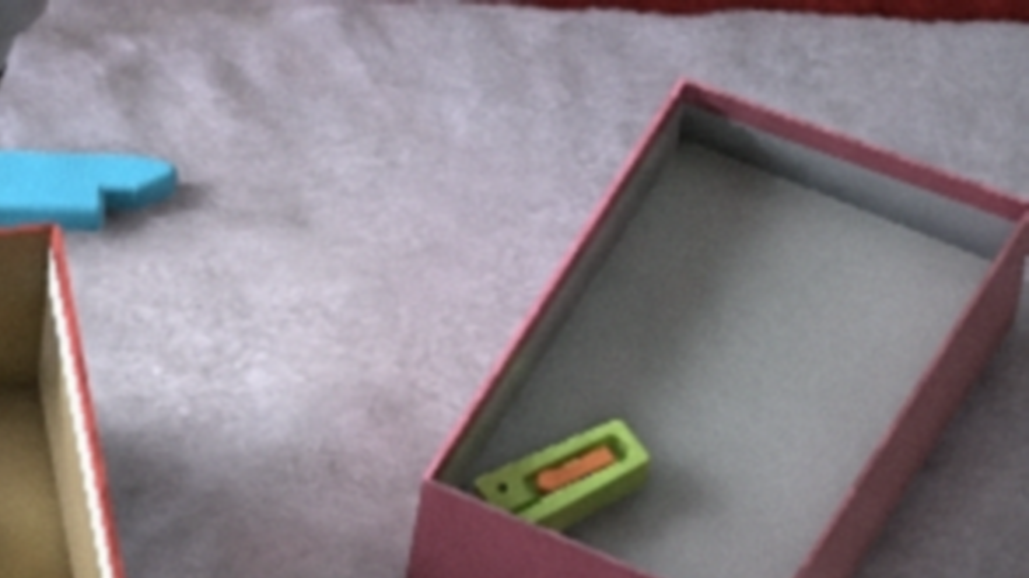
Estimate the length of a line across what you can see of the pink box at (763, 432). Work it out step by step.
Real size ~ 17.4 cm
Edge pixels: (542, 292), (891, 514)
Apparent size = sqrt((891 - 542)**2 + (514 - 292)**2) = 414 px
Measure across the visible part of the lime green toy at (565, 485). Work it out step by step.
Real size ~ 3.3 cm
Edge pixels: (550, 448), (580, 521)
Apparent size = sqrt((580 - 550)**2 + (521 - 448)**2) = 79 px
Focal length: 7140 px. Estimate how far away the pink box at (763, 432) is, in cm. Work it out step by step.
Distance from the camera = focal length * real size / apparent size = 7140 * 17.4 / 414 = 300.1 cm
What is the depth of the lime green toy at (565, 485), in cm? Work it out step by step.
Distance from the camera = focal length * real size / apparent size = 7140 * 3.3 / 79 = 298.3 cm
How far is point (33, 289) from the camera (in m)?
2.987
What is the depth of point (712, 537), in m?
2.971
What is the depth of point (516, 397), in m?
3.026
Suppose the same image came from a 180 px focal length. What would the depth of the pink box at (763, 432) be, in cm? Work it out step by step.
Distance from the camera = focal length * real size / apparent size = 180 * 17.4 / 414 = 7.6 cm
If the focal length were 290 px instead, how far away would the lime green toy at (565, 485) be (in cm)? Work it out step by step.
Distance from the camera = focal length * real size / apparent size = 290 * 3.3 / 79 = 12.1 cm
